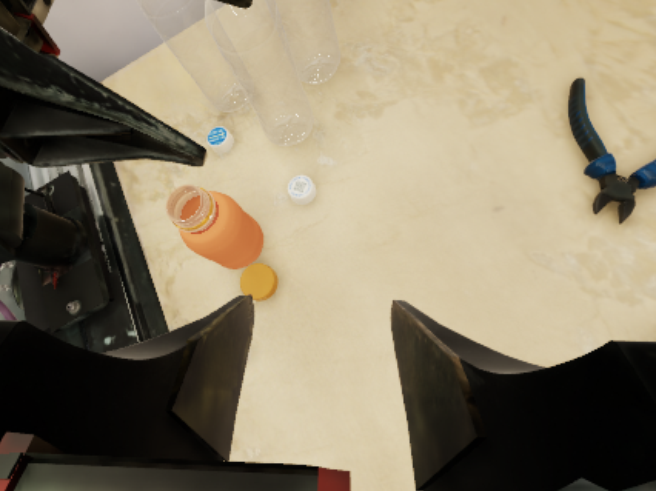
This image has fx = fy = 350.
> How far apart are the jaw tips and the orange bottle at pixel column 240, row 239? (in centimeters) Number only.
20.2
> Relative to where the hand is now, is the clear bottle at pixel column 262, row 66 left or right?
left
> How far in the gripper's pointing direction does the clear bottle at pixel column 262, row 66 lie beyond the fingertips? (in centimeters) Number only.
23.1
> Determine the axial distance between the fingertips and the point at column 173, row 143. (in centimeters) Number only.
4.6
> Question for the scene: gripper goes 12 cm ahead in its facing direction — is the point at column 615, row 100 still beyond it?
Yep
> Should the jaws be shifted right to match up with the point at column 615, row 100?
Yep
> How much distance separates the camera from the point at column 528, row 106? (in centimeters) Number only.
36.8
